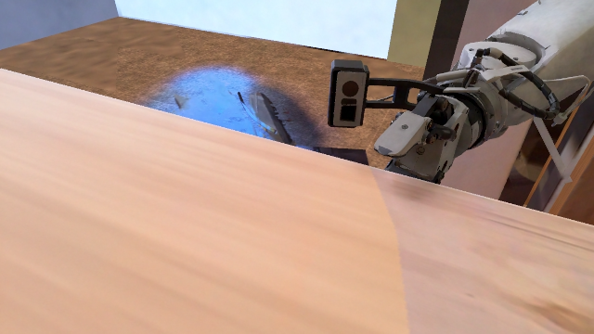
The surface at (x=120, y=223) has a depth from the camera of 23.2 cm.
The z-distance from the camera to the surface at (x=344, y=166) is 28.8 cm.
Seen from the camera, the surface at (x=99, y=142) lies at a depth of 30.9 cm.
From the lens, the surface at (x=86, y=123) is about 33.4 cm away.
By my estimate, the surface at (x=442, y=146) is 30.5 cm from the camera.
